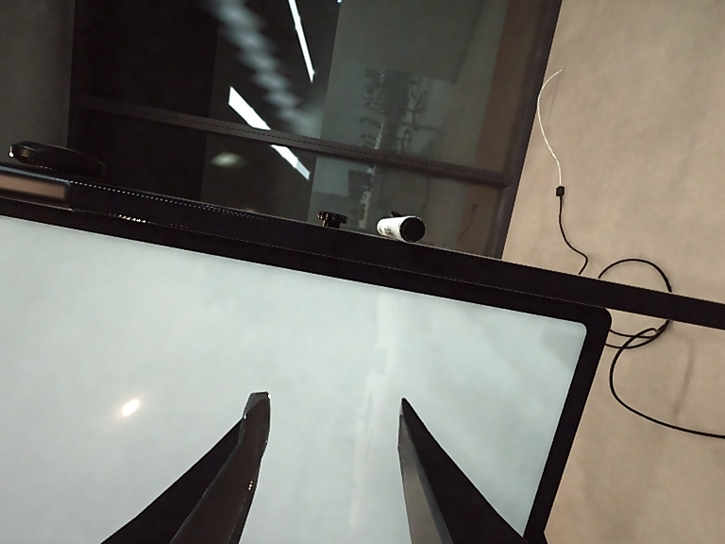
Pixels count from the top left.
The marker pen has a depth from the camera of nineteen centimetres.
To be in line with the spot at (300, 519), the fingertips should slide five centimetres left.
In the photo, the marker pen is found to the right of the gripper.
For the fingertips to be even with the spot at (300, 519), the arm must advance ten centimetres.
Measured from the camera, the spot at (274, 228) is twenty-two centimetres away.
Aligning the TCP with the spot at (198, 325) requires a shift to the left.
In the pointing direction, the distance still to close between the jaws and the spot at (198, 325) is thirteen centimetres.
